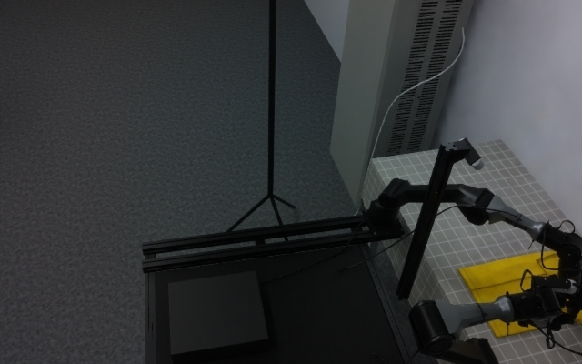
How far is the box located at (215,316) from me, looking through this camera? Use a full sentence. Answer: Measured from the camera, the box located at (215,316) is 1.44m away.
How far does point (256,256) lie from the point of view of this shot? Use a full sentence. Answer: The depth of point (256,256) is 1.68m.
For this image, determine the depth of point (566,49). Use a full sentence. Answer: The image puts point (566,49) at a depth of 1.72m.
